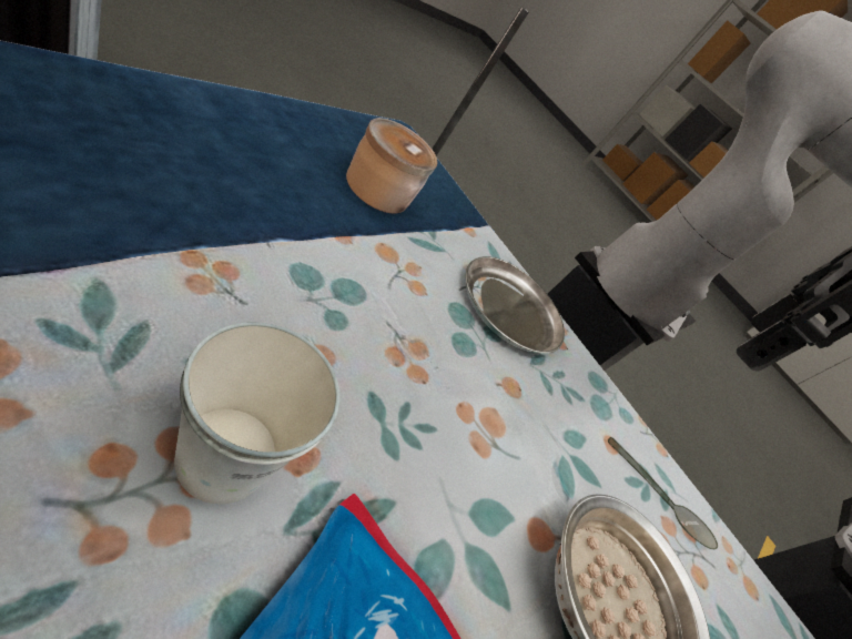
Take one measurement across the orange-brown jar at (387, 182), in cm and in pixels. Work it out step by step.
True size ≈ 7.7 cm
Edges: (352, 159), (412, 199)
Apparent size = √((412 − 352)² + (199 − 159)²) = 72 px
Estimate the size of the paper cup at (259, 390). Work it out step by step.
True size ≈ 7.1 cm
Edges: (183, 390), (339, 390)
Apparent size = 339 − 183 = 156 px
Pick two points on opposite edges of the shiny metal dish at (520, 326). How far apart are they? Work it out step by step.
True size ≈ 13.8 cm
Edges: (470, 262), (557, 349)
Apparent size = √((557 − 470)² + (349 − 262)²) = 123 px
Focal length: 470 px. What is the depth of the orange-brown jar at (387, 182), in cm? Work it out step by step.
Distance from the camera = focal length × true size / apparent size = 470 × 7.7 / 72 = 50.3 cm
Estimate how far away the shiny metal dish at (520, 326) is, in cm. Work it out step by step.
Distance from the camera = focal length × true size / apparent size = 470 × 13.8 / 123 = 52.7 cm
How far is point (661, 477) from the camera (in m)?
0.495
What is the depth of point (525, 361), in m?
0.495
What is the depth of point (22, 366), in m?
0.249
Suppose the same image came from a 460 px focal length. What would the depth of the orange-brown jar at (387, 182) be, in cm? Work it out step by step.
Distance from the camera = focal length × true size / apparent size = 460 × 7.7 / 72 = 49.2 cm
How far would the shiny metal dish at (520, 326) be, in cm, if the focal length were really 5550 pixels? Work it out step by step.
Distance from the camera = focal length × true size / apparent size = 5550 × 13.8 / 123 = 622.7 cm
